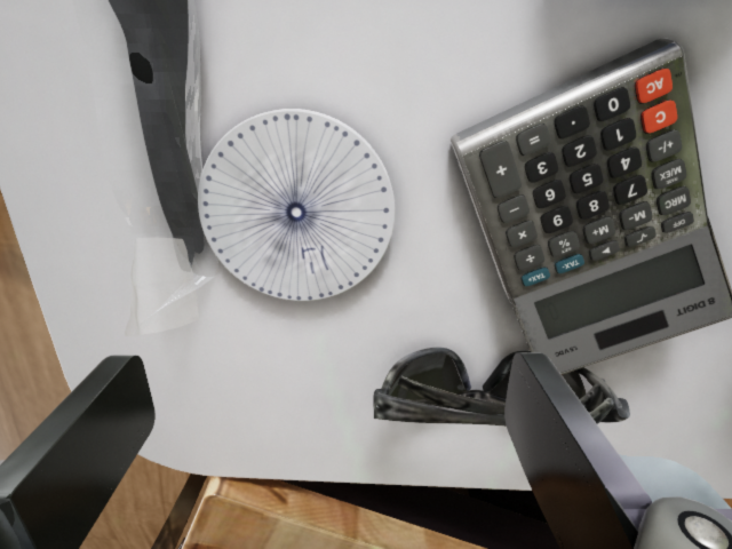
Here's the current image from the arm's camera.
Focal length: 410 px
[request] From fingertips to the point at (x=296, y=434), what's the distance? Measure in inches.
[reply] 8.1 in.
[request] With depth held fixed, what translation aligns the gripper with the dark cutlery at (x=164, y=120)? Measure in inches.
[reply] Left 3.1 in, then up 2.0 in.
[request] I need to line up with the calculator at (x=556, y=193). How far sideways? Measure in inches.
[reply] Right 4.1 in.
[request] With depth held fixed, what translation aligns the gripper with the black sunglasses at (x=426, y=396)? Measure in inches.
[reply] Right 1.7 in, then down 3.1 in.
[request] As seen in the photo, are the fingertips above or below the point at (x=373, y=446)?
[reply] Above.
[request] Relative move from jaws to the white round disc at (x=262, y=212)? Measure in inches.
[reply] Left 1.7 in, then up 0.3 in, then forward 4.6 in.
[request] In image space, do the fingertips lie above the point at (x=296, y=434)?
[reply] Yes.
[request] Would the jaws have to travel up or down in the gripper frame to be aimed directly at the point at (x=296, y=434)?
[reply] Down.
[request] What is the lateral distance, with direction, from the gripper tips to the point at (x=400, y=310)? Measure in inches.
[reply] Right 1.3 in.
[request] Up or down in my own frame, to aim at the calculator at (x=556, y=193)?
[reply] Up.
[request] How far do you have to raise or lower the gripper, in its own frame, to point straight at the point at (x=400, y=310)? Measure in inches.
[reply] Down 2.2 in.
